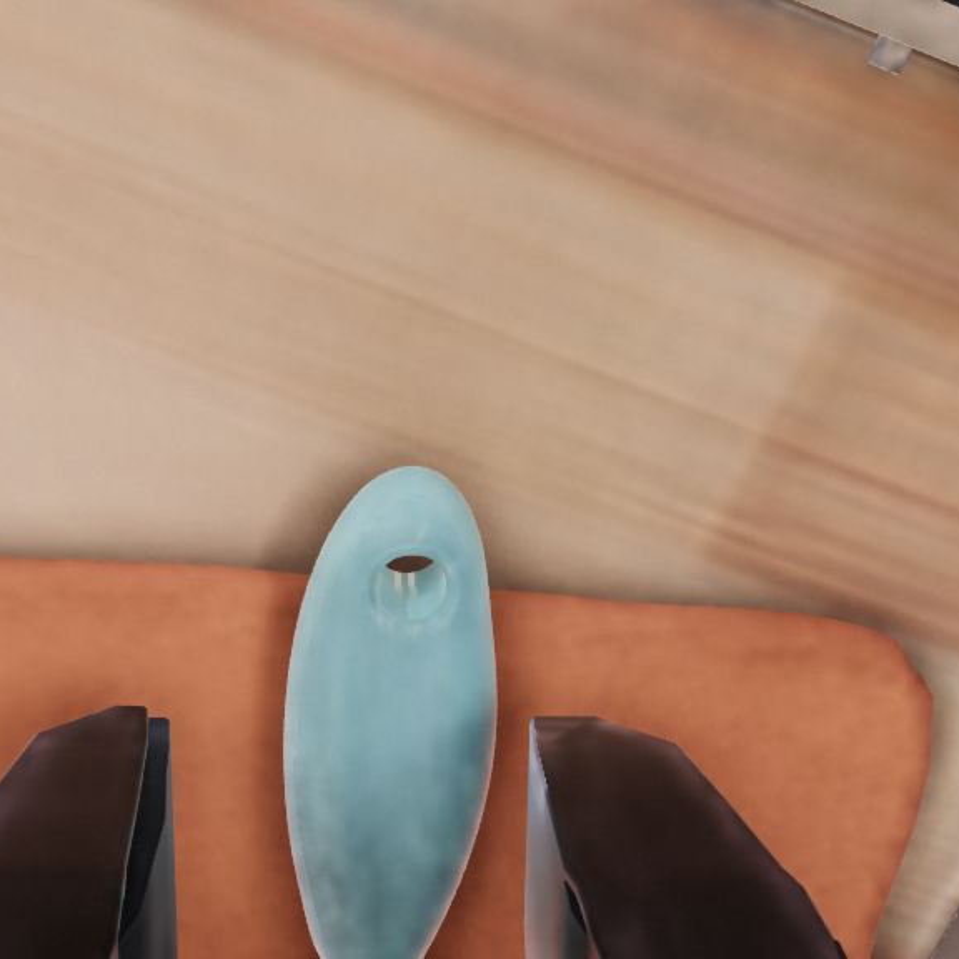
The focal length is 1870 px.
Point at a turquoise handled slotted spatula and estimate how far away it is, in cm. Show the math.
Pixel: (375, 725)
Endpoints: (284, 712), (496, 712)
Apparent span = 496 - 284 = 212 px
Physical span ≈ 1.9 cm
Distance = focal length × physical span / apparent span = 1870 × 1.9 / 212 = 16.8 cm
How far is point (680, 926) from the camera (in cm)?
12.4
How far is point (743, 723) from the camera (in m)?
0.179
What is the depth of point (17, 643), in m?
0.175
